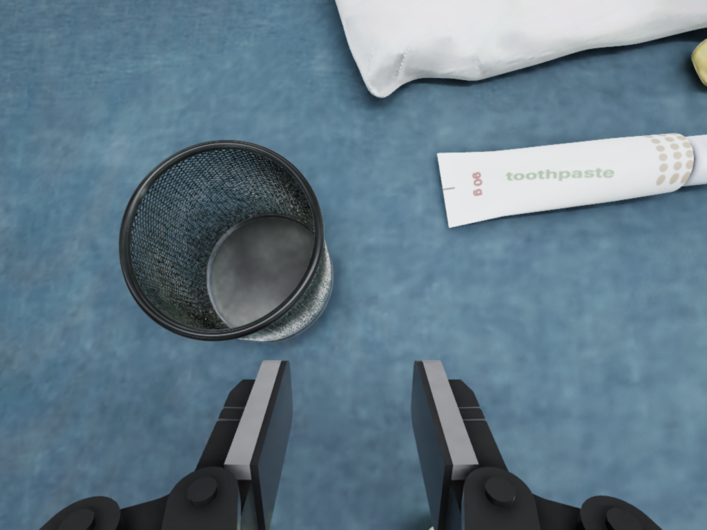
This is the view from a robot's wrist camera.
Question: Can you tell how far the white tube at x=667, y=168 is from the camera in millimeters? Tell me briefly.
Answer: Depth: 252mm.

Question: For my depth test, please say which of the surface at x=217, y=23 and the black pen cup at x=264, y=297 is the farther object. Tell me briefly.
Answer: The surface at x=217, y=23.

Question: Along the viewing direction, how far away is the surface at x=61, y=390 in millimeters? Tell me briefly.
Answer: Maybe 255mm.

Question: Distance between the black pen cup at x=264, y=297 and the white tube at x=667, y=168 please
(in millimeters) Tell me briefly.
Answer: Around 261mm.

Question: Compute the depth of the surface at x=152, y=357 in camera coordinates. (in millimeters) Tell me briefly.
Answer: Close to 260mm.

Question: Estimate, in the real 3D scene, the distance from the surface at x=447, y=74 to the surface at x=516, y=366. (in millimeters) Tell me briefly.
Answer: ~204mm

